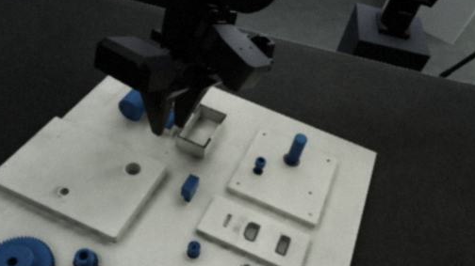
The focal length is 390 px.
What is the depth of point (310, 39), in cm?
204.4
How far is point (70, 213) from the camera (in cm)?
38.7
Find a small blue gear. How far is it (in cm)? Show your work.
Pixel: (81, 262)
Edge pixels: (72, 261), (98, 261)
Span in the image = 98 - 72 = 26 px
Physical span ≈ 2.4 cm
Depth = focal length · physical span / span in the image = 390 · 2.4 / 26 = 36.0 cm
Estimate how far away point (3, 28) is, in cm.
57.2
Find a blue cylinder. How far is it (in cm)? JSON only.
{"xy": [296, 143], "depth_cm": 45.3}
